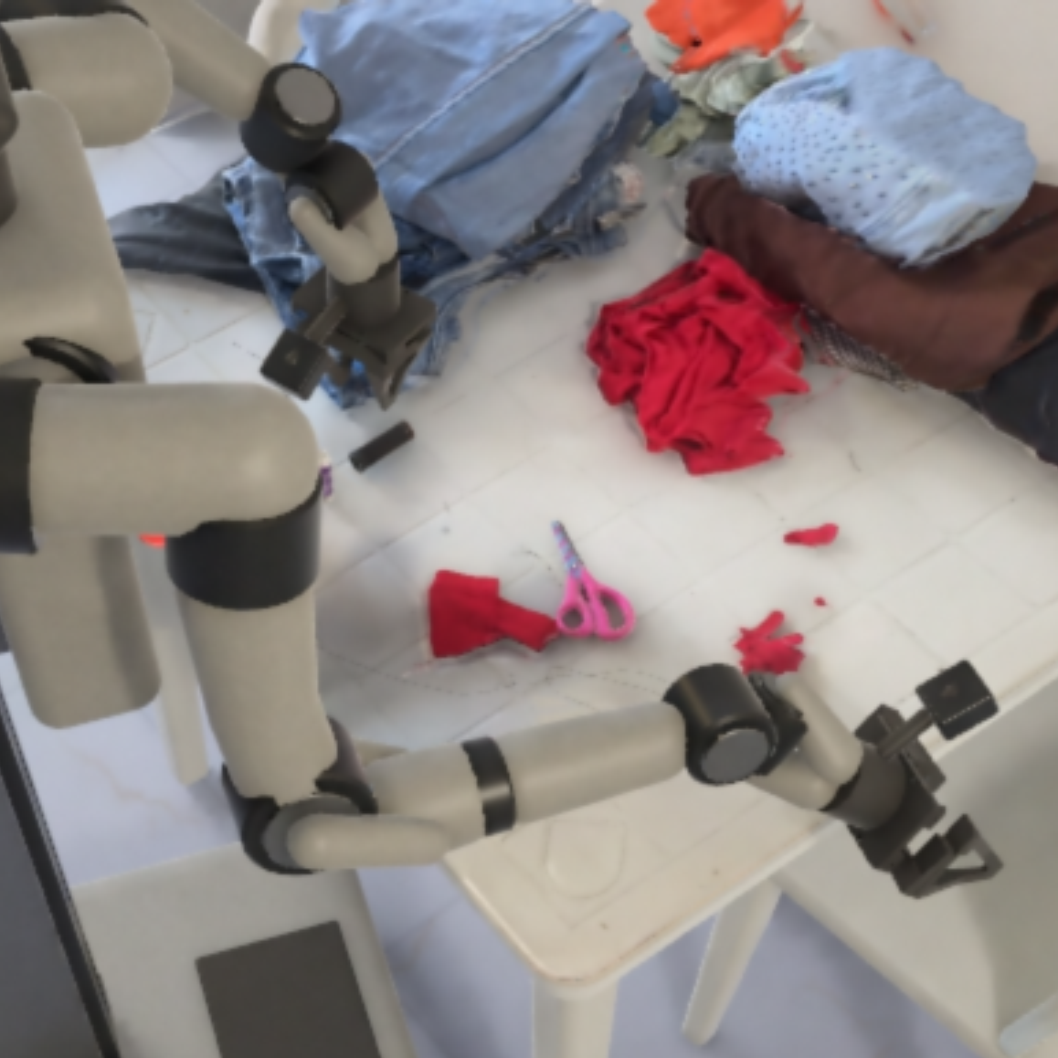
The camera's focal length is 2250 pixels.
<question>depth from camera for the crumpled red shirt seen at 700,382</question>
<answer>~190 cm</answer>
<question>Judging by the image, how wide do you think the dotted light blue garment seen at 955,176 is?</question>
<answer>~24 cm</answer>
